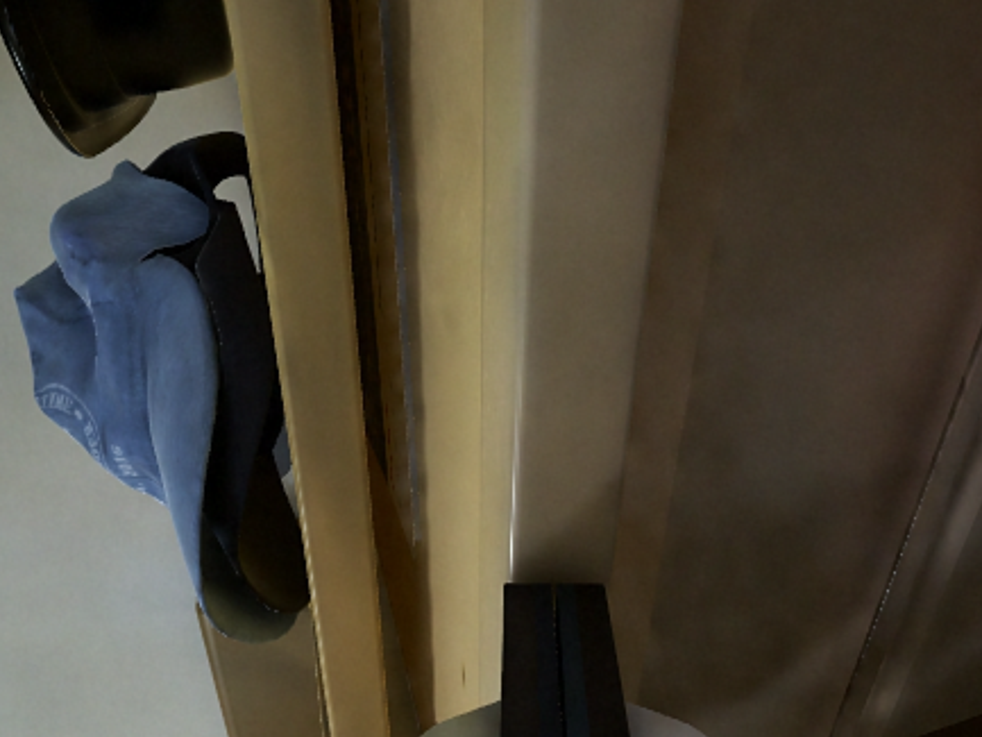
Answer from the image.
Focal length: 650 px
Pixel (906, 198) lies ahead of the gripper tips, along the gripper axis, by 9.7 cm.
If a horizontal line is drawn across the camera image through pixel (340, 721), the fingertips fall above it.
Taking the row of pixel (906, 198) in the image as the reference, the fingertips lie below it.
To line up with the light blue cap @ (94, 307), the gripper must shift left.
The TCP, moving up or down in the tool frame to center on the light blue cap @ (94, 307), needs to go 1.2 cm up.
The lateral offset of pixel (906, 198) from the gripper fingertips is 9.8 cm right.
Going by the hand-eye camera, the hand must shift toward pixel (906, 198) up.
